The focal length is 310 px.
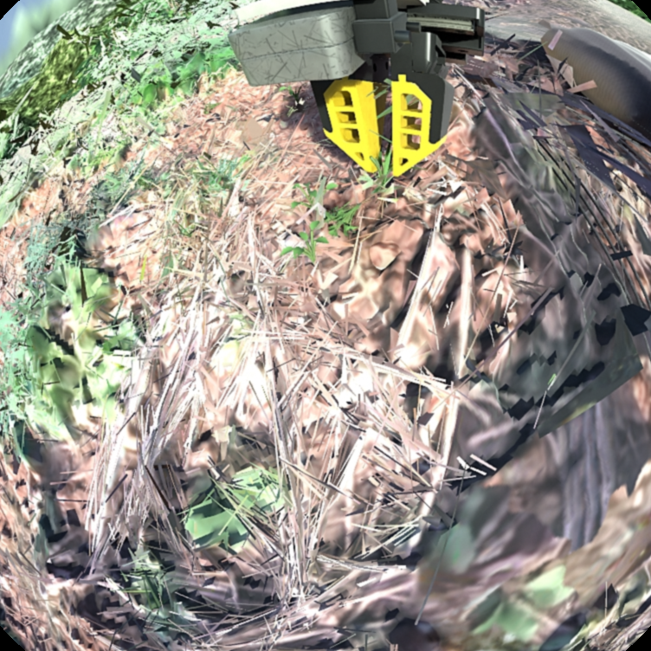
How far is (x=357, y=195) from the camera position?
22.5cm

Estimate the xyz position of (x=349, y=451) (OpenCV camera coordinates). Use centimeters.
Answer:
(1.5, 7.9, 18.0)

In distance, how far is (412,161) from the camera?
14.7cm

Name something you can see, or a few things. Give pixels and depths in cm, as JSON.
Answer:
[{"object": "green grass tuft", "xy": [385, 169], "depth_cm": 16.2}]

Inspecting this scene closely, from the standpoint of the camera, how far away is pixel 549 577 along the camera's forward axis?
99 mm

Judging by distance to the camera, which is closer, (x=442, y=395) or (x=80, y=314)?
(x=442, y=395)

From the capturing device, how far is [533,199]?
6.94 inches

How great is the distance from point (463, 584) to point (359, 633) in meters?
0.071

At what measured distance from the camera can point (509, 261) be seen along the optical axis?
16.7 centimetres

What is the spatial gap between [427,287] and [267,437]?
0.142 meters

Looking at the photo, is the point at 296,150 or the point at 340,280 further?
the point at 296,150

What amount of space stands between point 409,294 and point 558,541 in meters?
0.176

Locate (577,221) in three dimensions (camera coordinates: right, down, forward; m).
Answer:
(0.190, -0.078, 0.167)

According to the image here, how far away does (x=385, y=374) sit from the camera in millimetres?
172

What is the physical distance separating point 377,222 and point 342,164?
0.315 ft

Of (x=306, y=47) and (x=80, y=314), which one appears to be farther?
(x=80, y=314)

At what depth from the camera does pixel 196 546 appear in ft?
0.498

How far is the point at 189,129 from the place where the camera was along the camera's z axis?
363 millimetres
